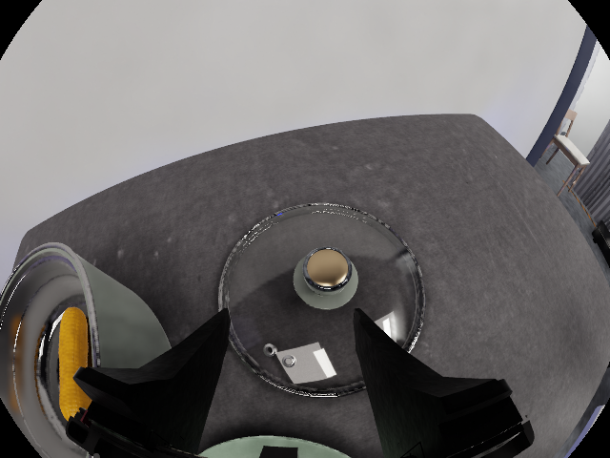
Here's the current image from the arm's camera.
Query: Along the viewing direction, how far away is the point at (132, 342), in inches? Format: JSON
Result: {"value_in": 5.5}
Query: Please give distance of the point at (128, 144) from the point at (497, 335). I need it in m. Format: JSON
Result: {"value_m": 0.667}
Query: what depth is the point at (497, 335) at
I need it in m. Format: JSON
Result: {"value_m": 0.215}
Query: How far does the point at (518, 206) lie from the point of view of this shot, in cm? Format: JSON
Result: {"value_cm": 33.5}
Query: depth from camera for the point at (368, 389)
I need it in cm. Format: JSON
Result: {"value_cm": 9.3}
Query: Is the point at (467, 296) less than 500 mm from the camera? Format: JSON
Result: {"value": true}
